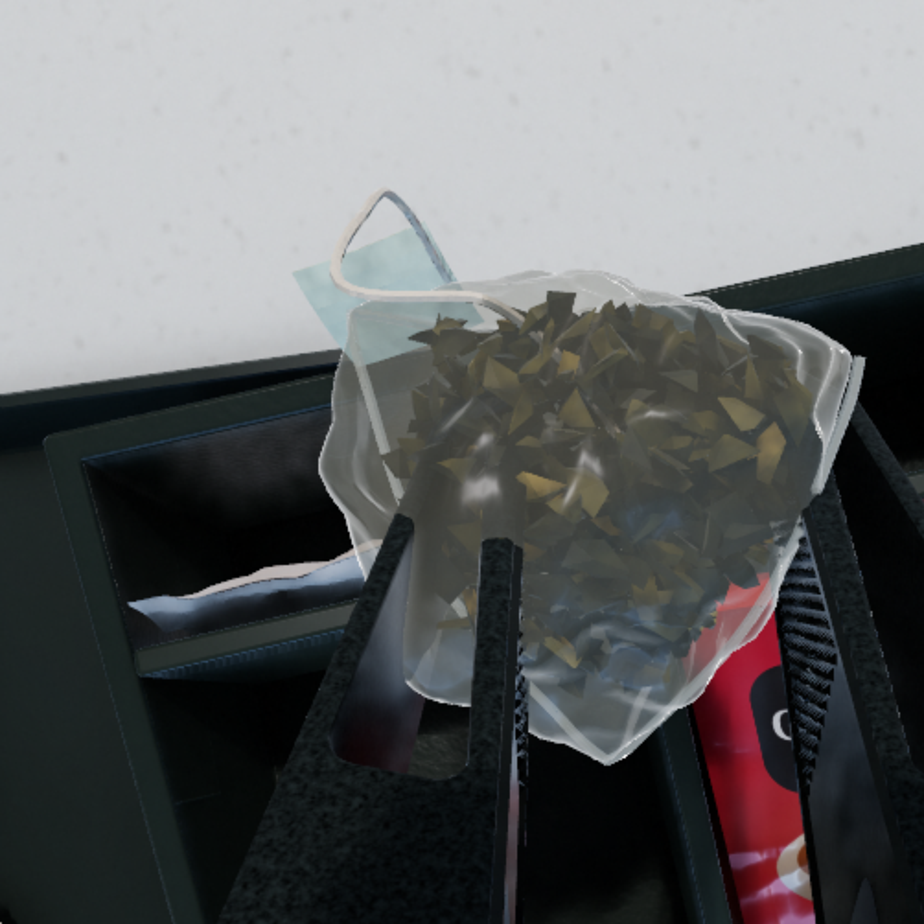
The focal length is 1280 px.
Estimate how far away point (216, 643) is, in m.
0.194
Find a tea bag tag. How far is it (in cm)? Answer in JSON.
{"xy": [389, 262], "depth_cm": 16.8}
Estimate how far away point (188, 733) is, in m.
0.213
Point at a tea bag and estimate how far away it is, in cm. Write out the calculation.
Location: (691, 523)
Edges: (331, 402), (783, 574)
Size in pixels = sqrt((783 - 331)^2 + (574 - 402)^2) = 484 px
Physical size: about 4.1 cm
Distance = focal length * physical size / size in pixels = 1280 * 4.1 / 484 = 10.8 cm
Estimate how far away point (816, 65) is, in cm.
29.8
